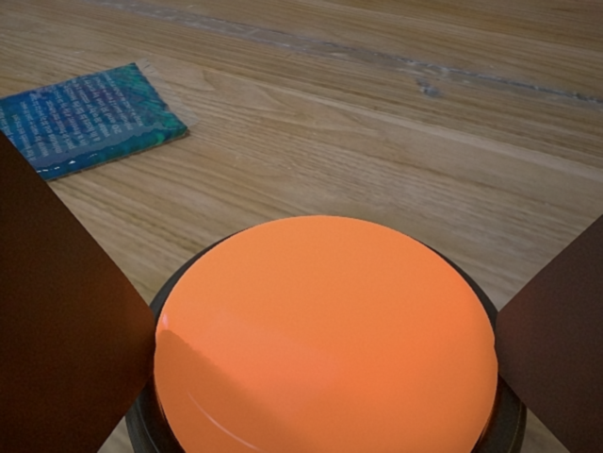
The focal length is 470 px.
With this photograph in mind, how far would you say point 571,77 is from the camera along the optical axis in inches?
13.53

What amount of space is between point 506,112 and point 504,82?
44 mm

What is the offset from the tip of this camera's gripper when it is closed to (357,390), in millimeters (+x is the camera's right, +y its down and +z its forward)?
(7, 7, -11)

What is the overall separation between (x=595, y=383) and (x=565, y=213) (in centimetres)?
20.2

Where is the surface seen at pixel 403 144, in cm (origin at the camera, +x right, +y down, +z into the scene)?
(6.3, -5.1, 28.9)

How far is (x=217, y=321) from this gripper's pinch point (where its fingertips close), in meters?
0.021

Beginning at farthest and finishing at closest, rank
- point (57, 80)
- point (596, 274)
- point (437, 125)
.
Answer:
point (57, 80)
point (437, 125)
point (596, 274)

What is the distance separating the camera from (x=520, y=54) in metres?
0.375

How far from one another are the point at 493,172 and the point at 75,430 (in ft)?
0.833

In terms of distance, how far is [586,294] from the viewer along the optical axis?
0.065 metres

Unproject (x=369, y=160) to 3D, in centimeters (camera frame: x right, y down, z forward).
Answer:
(4.1, -3.9, 27.9)

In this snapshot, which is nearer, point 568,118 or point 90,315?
point 90,315

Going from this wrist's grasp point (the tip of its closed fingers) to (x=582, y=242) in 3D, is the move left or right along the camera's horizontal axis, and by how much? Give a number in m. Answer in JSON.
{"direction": "right", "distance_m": 0.036}

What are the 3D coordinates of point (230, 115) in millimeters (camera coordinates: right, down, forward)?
(-49, -76, 322)

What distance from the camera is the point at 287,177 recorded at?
0.269 m

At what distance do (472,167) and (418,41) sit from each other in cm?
18.0

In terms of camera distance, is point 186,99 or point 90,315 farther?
point 186,99

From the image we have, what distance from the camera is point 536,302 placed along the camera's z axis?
0.078m

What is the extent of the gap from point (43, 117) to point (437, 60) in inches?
11.45

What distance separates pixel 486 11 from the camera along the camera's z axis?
443mm

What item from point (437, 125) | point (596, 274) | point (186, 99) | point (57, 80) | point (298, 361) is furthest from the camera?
point (57, 80)

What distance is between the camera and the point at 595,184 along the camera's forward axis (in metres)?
0.256

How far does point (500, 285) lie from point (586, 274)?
15.2cm

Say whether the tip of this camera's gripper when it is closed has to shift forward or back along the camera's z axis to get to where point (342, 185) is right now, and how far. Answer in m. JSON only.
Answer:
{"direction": "forward", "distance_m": 0.168}

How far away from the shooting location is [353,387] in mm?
85

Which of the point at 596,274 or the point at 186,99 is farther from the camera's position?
the point at 186,99

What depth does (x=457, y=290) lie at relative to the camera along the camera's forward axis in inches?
4.11
